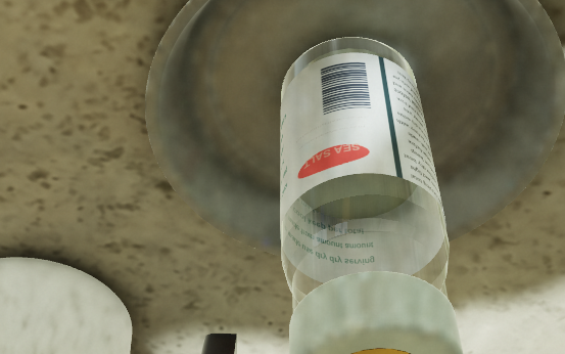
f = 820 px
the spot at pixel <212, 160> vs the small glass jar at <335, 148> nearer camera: the small glass jar at <335, 148>
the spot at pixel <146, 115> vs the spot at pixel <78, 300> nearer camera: the spot at pixel <146, 115>
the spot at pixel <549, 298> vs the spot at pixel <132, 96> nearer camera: the spot at pixel <132, 96>
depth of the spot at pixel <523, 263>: 351 mm
